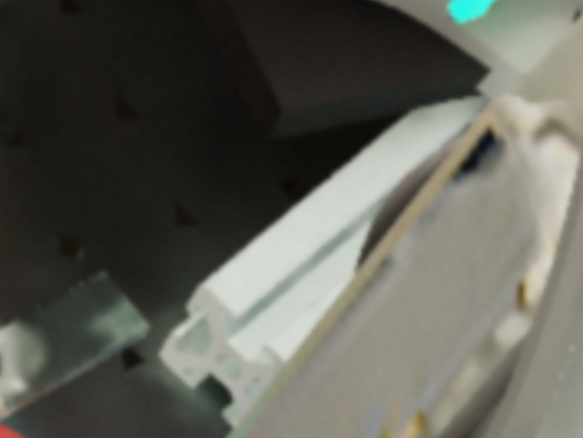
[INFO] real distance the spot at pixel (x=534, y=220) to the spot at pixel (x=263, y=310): 0.178 metres
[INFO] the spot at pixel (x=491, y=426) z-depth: 0.602 metres
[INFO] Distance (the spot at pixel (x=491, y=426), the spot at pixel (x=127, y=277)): 0.197 metres
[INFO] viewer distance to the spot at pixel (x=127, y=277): 0.789 metres
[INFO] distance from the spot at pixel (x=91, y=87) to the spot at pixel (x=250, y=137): 0.032 metres
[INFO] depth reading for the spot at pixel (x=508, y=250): 0.605 metres
